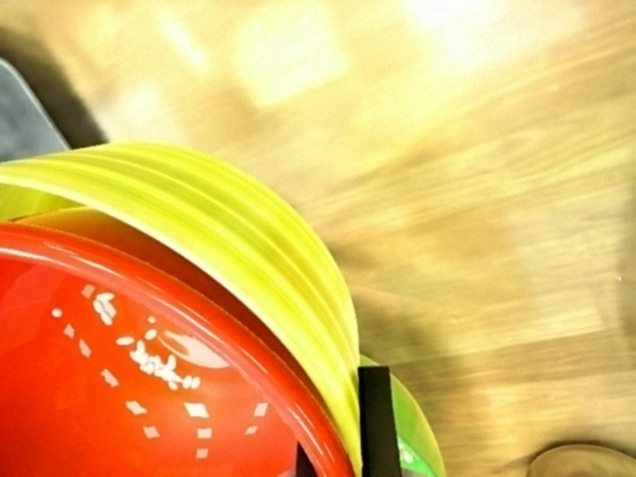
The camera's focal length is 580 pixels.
What's the distance from my viewpoint to the yellow bowl located at <268, 259>? Round it. Around 0.10 m
Depth reading at pixel <396, 290>? Round it. Around 0.31 m
Pixel <396, 28> — depth? Round it. Around 0.24 m
Please tell me the depth of pixel <627, 359> as seen from the camera. Round it. Around 0.28 m
Judge whether pixel <411, 67> lies more than 0.5 m away from the camera. (Y/N) N
Pixel <413, 216> vs pixel <8, 436>: is the first one nearer the camera? (Y/N) N
